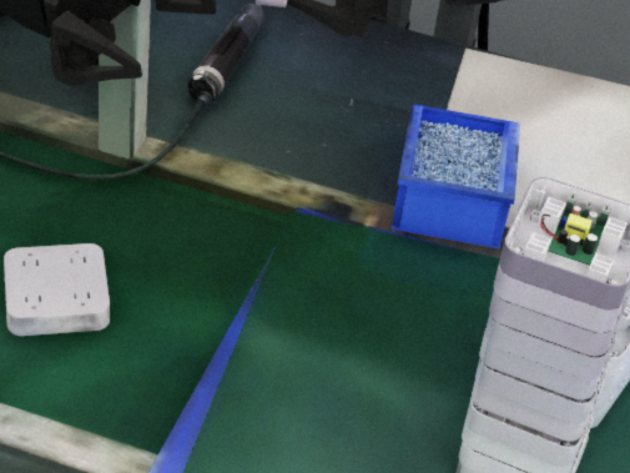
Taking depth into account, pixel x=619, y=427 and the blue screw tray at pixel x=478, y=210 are 0.9 ft apart.
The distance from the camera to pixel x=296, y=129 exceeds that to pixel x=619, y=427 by 0.9 ft.
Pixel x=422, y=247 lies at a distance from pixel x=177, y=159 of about 0.9 ft.
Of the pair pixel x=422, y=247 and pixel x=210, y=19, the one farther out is pixel x=210, y=19.
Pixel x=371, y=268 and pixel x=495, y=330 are 1.1 ft apart.
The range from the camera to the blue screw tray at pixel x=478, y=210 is 4.6 ft.
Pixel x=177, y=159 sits 4.9 ft from the camera.
